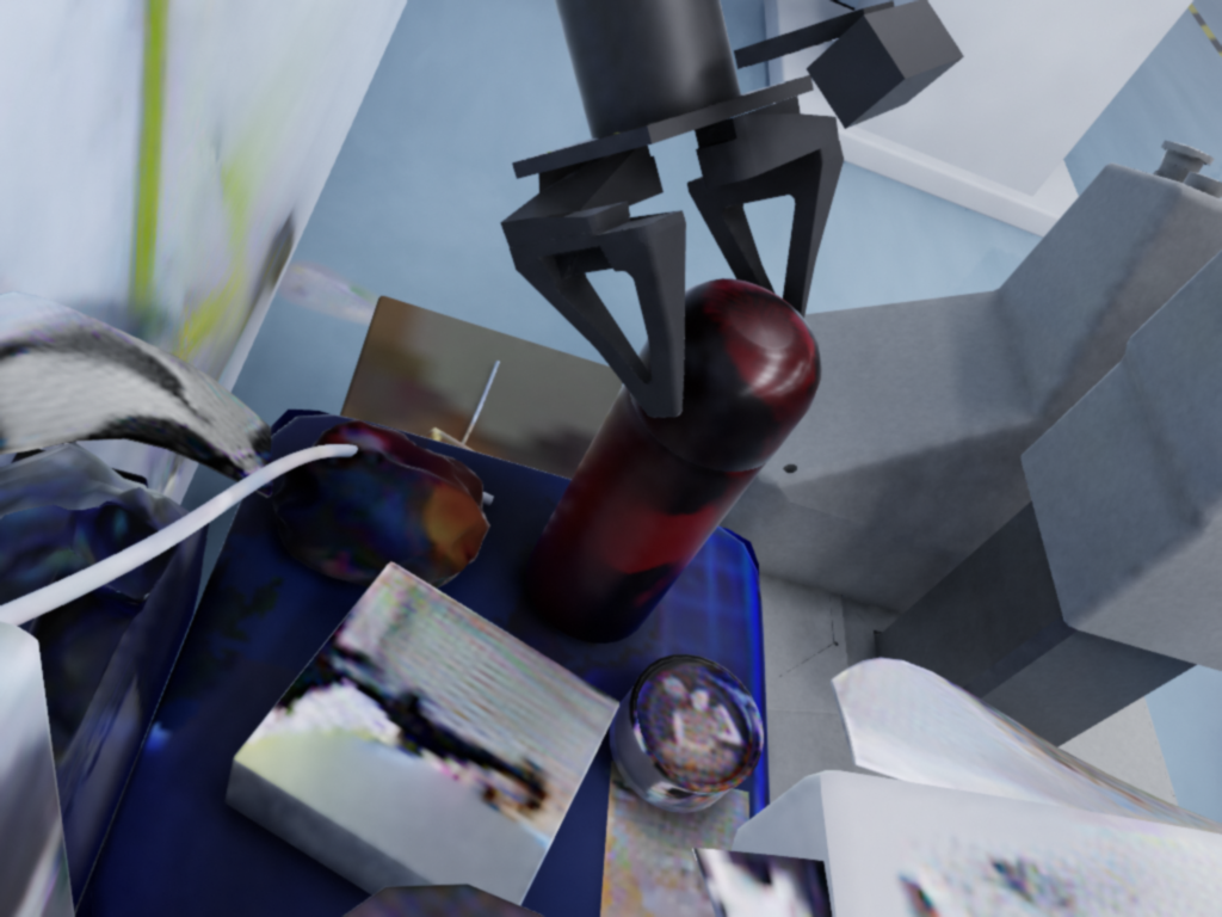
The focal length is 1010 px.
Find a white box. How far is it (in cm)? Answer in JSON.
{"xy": [491, 748], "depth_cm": 41.2}
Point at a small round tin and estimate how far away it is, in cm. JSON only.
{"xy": [686, 731], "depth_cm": 47.1}
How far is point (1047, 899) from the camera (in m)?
0.22
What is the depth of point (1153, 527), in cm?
61.7
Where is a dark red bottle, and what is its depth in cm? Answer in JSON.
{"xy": [747, 355], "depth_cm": 37.6}
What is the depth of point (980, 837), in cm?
22.0
